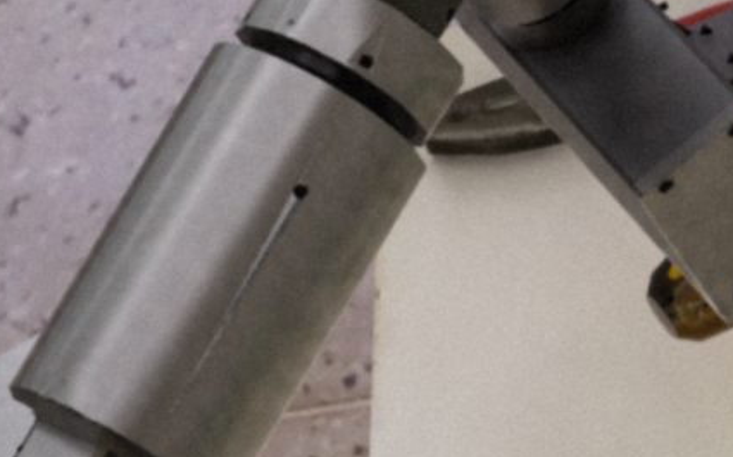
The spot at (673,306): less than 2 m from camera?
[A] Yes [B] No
A
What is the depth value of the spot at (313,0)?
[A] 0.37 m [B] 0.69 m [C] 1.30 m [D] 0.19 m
C
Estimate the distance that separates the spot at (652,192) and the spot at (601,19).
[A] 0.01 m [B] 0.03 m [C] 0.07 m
C
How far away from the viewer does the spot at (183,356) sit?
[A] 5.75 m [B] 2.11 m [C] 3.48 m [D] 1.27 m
D
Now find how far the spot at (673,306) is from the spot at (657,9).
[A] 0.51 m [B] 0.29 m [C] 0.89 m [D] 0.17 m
D
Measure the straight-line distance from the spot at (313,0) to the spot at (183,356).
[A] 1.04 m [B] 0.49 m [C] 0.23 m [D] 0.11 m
D
